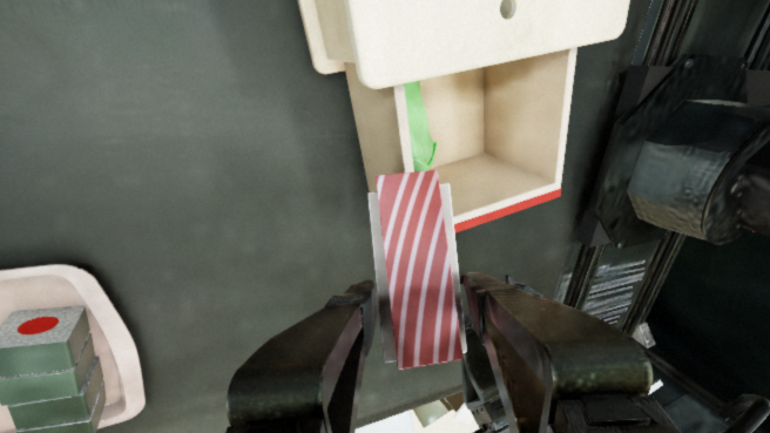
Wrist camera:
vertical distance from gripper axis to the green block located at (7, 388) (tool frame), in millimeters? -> It's 92 millimetres down.
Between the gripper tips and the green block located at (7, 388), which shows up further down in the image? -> The green block located at (7, 388) is further down in the image.
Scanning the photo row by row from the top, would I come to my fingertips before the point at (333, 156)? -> No.
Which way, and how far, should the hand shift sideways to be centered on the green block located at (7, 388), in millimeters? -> 245 millimetres left or so.
